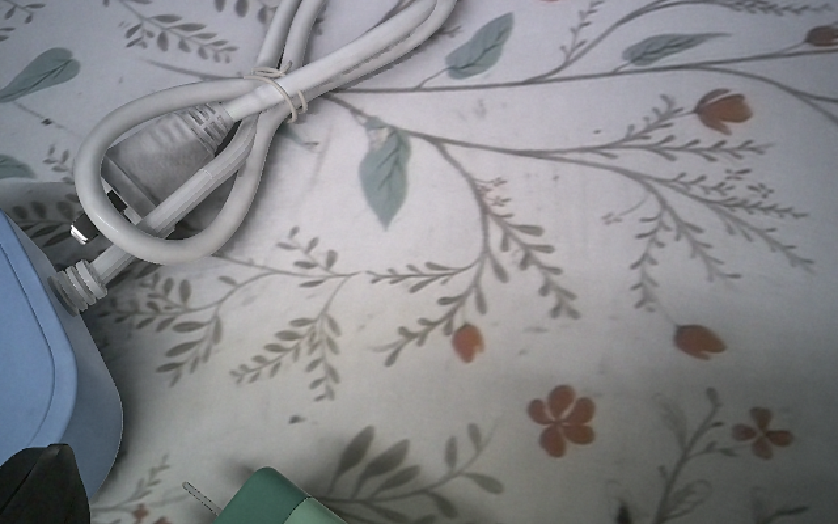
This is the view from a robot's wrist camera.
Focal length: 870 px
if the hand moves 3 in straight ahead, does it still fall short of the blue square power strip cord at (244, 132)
Yes
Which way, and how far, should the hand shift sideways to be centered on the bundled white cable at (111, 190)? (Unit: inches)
left by 3.5
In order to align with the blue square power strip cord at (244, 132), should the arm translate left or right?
left
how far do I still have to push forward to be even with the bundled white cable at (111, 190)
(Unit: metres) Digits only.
0.132
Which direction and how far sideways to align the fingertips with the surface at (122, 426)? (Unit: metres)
left by 0.080
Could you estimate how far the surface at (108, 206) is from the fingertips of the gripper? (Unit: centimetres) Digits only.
15.1
